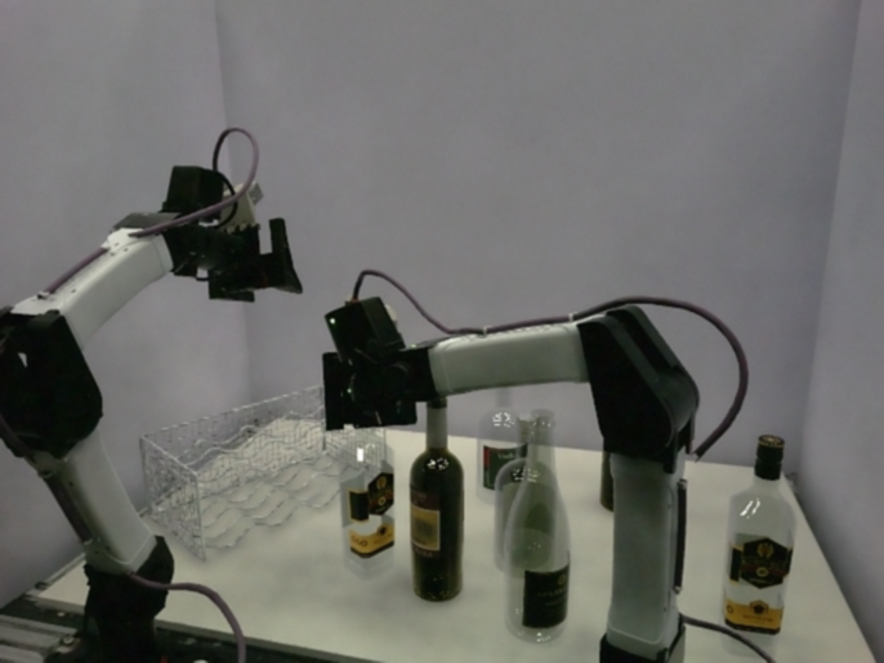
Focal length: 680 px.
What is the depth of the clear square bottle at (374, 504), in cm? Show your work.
True size: about 8.0 cm
Edge pixels: (340, 506), (394, 503)
Size in pixels = sqrt((394 - 340)^2 + (506 - 503)^2) = 54 px
Depth = focal length * true size / size in pixels = 680 * 8.0 / 54 = 100.7 cm
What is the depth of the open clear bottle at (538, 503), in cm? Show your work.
True size: about 30.3 cm
Edge pixels: (534, 644), (542, 409)
Size in pixels = sqrt((542 - 534)^2 + (644 - 409)^2) = 235 px
Depth = focal length * true size / size in pixels = 680 * 30.3 / 235 = 87.7 cm
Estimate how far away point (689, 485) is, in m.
1.291
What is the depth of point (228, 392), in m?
1.539
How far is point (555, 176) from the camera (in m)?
1.339
